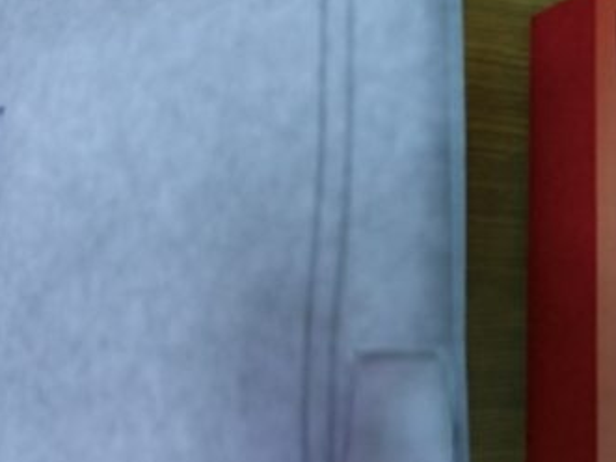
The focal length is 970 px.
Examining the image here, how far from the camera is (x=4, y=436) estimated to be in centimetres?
15.1

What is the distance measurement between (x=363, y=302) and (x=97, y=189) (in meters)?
0.05

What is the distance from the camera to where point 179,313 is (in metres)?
0.14

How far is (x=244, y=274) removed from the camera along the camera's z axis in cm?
12.8

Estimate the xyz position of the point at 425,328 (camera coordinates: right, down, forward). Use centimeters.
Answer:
(1.3, 1.1, 10.6)

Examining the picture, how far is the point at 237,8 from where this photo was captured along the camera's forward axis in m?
0.14

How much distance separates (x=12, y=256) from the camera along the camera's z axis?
6.07 inches

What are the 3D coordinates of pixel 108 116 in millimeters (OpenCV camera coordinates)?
(-29, -17, 147)

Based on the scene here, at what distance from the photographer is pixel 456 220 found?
0.11 m

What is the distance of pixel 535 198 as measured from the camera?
0.32m

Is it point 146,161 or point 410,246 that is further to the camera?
point 146,161

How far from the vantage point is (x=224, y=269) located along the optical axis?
131mm

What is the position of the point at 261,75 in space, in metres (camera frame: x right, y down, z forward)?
(-0.006, -0.021, 0.134)

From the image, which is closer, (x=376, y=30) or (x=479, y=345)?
(x=376, y=30)

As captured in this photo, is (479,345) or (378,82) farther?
(479,345)

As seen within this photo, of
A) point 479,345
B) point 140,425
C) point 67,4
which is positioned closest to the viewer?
point 140,425

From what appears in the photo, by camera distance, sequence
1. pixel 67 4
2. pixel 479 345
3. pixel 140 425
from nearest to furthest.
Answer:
1. pixel 140 425
2. pixel 67 4
3. pixel 479 345

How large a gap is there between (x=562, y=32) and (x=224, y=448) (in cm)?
22.8

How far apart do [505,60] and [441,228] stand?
0.747ft

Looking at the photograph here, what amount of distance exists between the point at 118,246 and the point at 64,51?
3.3 centimetres

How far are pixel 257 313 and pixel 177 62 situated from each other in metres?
0.04

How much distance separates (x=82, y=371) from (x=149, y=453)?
0.68 inches

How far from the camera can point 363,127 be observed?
0.12m
